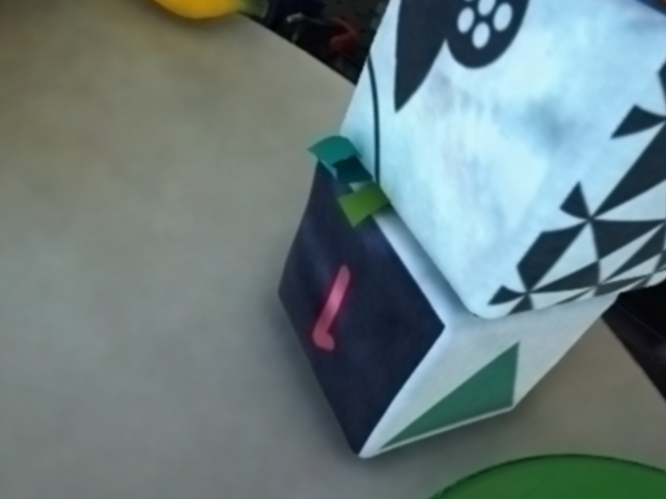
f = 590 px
In three-dimensional space, how far apart are the point at column 475, row 235 and the point at column 654, row 23? Tell me briefly. -> Around 2.3 inches, point to point.
What's the range from the camera to the fabric cube at column 527, row 37? Tell me briefly. -> I'd estimate 4.7 inches.
Depth to the point at column 654, row 23, please. Tell me briefly. -> 3.9 inches or so.
how far away is the point at column 558, row 251 from the camera in this shot
Tell me briefly. -> Close to 5.1 inches.
in the picture how much farther away the point at column 397, row 193 is than the point at column 475, row 235
Tell me briefly. -> 0.9 inches.
Tell me which of the point at column 405, row 252 and the point at column 377, row 475 is more distant from the lens. Tell me briefly. -> the point at column 377, row 475
distance camera the point at column 594, row 93
Tell me briefly. -> Depth: 4.4 inches.
